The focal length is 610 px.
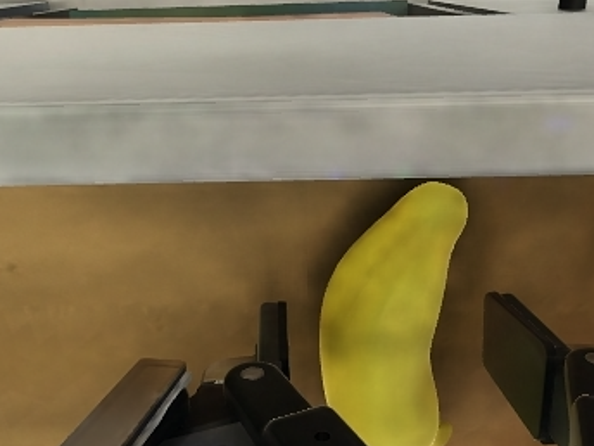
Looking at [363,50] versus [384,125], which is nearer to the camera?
[384,125]

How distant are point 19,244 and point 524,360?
0.134 meters

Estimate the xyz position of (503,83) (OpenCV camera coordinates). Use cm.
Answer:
(3.1, -2.1, 9.1)

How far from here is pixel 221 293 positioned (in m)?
0.178

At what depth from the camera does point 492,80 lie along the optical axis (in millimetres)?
94

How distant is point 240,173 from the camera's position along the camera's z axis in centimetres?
8.6

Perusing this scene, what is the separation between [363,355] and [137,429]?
0.074 m

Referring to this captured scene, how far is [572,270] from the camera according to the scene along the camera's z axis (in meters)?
0.178

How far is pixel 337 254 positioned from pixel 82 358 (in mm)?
88

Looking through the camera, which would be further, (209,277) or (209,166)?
(209,277)

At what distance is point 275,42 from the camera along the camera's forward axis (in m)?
0.150

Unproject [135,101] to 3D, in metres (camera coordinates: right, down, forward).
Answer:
(-0.023, -0.017, 0.084)

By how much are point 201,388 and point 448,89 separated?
0.256 feet

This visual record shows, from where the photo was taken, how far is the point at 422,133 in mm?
85

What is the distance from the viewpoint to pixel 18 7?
493 mm

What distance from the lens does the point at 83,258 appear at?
0.170 metres

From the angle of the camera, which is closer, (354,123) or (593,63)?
(354,123)

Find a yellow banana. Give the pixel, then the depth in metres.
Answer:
(372,327), 0.154 metres
